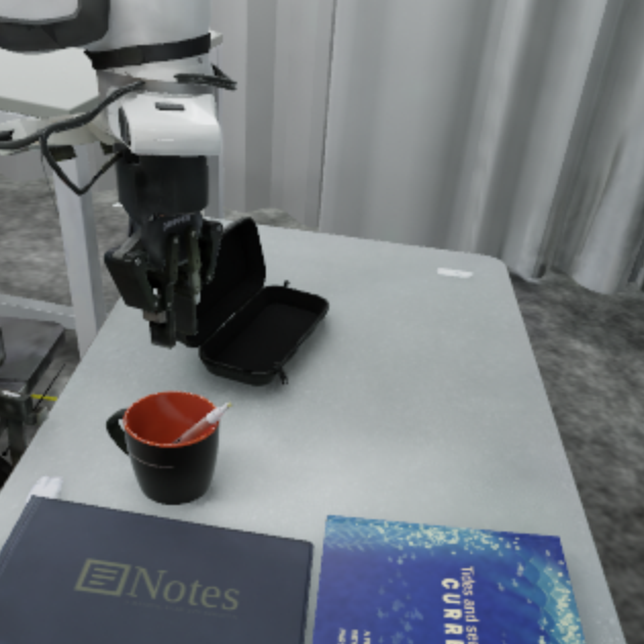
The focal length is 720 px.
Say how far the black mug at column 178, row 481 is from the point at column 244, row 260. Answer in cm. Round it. 46 cm
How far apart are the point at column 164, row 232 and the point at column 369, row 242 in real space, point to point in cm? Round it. 74 cm
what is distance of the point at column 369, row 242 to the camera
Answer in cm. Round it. 136 cm
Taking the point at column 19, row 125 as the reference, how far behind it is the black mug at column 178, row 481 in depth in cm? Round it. 10 cm
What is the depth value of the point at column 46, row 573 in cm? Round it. 62 cm
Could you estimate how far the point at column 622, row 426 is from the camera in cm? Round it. 221 cm
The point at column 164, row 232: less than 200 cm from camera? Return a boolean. true
